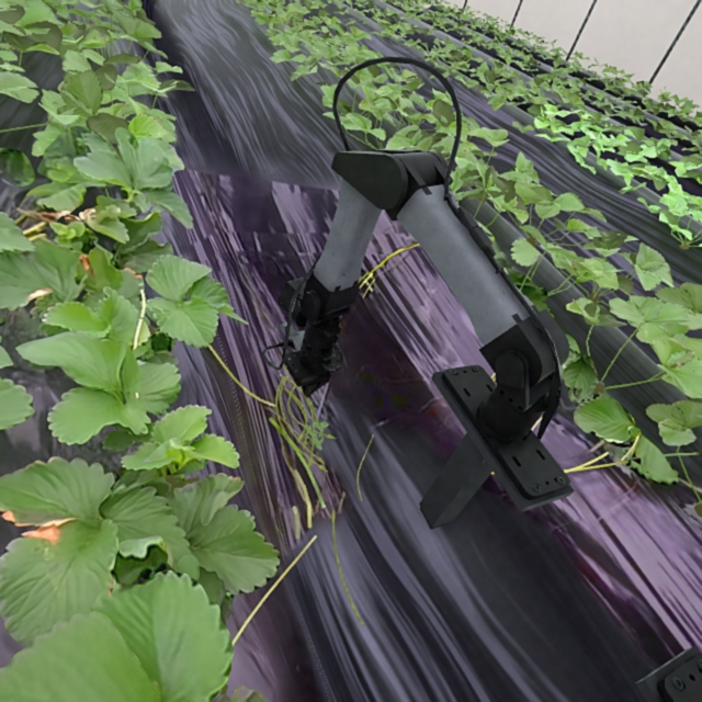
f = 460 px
**What distance separates the spot at column 434, row 200 from the camera? No need to be exact. Answer in a sentence.**
It's about 54 cm away.

**What's the camera's distance to the spot at column 692, row 684? No need to be exact. Tell me briefly.**
Close to 40 cm.

**distance from camera to the spot at column 212, row 619? No need to be exact. Tell me briefly.**
29 cm or so.

